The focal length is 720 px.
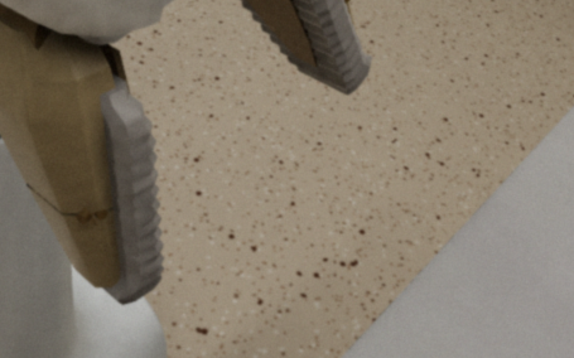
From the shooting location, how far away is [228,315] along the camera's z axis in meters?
1.21

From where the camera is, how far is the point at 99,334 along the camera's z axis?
81.5cm

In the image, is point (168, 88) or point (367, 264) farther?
point (168, 88)

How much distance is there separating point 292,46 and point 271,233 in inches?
43.58

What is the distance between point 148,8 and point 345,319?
115.0 centimetres

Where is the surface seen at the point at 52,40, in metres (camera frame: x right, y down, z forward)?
(-0.053, -0.031, 0.164)

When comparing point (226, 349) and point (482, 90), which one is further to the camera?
point (482, 90)

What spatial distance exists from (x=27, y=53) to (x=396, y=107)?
61.31 inches

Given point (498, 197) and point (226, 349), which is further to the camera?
point (226, 349)

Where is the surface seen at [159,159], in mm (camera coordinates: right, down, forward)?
(-247, -38, 1410)

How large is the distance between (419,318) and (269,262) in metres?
1.10

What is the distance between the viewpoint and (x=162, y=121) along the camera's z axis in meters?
1.48

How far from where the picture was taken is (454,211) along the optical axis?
1494mm

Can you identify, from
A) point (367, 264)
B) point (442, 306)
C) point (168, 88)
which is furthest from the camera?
point (168, 88)

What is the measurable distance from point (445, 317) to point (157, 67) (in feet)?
4.76

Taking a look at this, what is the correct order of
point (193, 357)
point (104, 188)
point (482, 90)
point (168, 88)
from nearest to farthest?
point (104, 188)
point (193, 357)
point (168, 88)
point (482, 90)

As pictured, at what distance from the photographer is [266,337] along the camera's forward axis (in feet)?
3.93

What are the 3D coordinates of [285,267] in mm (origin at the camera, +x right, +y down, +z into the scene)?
(-2, 160, 1302)

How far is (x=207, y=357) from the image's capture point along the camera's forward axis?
3.780 ft

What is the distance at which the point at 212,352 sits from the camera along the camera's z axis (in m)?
1.16

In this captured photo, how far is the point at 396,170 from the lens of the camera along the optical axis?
1537mm

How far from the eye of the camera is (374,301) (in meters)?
1.29

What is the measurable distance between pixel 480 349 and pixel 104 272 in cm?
11.1
